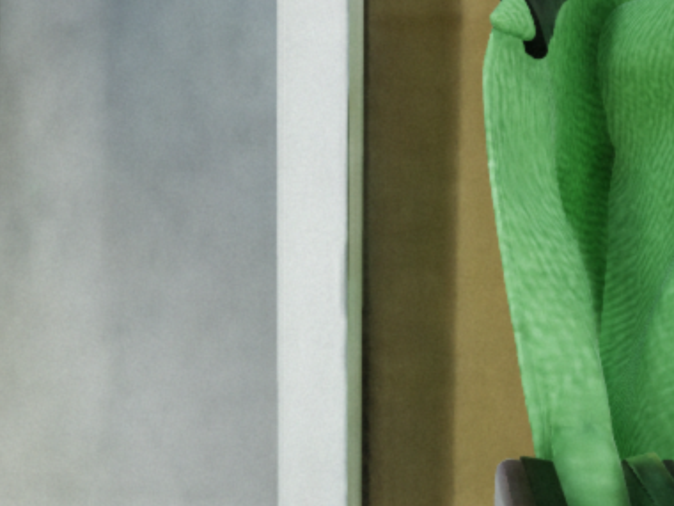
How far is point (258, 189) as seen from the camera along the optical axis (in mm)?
773

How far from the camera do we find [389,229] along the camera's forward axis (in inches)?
10.90

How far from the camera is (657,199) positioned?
9.42 inches

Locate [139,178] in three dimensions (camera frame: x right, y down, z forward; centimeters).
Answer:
(-12.1, -4.5, 77.7)

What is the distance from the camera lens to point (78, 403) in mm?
783

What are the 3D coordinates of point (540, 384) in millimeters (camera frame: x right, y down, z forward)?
(27, 18, 168)

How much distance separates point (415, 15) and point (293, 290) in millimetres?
89

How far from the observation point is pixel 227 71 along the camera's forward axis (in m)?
0.772

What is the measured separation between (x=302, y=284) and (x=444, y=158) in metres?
0.077

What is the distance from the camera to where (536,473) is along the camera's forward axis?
0.157 metres

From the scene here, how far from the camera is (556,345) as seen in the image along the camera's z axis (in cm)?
17.1

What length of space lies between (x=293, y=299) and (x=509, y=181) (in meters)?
0.047

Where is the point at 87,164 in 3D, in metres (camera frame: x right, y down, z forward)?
(-0.153, -0.054, 0.779)

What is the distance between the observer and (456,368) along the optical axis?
27.8 cm

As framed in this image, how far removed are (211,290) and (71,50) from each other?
0.553ft

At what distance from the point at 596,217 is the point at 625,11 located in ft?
0.129

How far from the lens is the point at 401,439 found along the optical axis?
27.8 centimetres

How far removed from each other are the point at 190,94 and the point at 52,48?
0.090m
